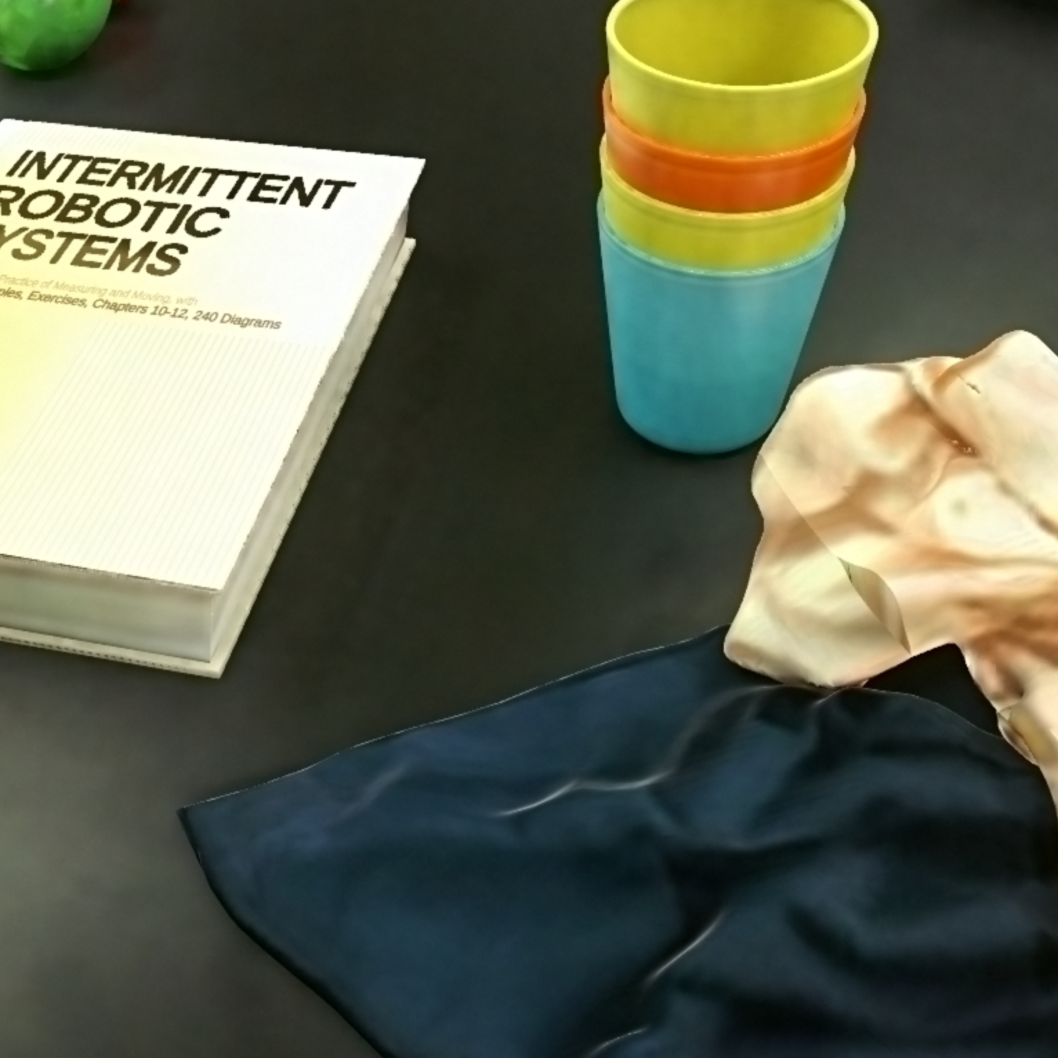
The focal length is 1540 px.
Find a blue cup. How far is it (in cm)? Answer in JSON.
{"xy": [680, 390], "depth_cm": 50.8}
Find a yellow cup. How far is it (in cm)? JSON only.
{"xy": [785, 93], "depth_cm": 42.4}
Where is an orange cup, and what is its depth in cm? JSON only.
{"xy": [729, 184], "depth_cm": 44.5}
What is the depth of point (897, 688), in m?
0.451
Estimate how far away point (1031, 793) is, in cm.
39.6
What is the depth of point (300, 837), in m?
0.416
